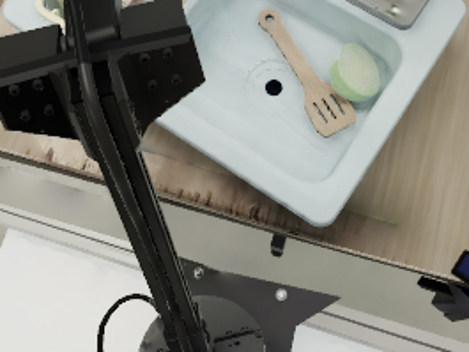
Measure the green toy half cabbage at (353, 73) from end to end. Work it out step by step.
True span ≈ 5.5 cm
Endpoints: (341, 49), (366, 99)
Apparent span = sqrt((366 - 341)^2 + (99 - 49)^2) = 56 px
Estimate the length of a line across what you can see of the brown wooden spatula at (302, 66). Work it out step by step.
True span ≈ 15.8 cm
Endpoints: (267, 7), (341, 130)
Apparent span = sqrt((341 - 267)^2 + (130 - 7)^2) = 144 px
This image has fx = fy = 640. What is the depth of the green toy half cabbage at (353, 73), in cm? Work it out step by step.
Depth = focal length * true span / apparent span = 640 * 5.5 / 56 = 62.9 cm
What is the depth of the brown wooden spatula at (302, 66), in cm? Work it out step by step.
Depth = focal length * true span / apparent span = 640 * 15.8 / 144 = 70.2 cm
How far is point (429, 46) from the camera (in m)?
0.61
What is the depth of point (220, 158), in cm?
58.4
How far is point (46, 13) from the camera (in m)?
0.65
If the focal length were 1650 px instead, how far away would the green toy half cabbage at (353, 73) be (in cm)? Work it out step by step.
Depth = focal length * true span / apparent span = 1650 * 5.5 / 56 = 162.1 cm
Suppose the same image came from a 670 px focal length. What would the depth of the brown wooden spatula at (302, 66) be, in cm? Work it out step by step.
Depth = focal length * true span / apparent span = 670 * 15.8 / 144 = 73.5 cm
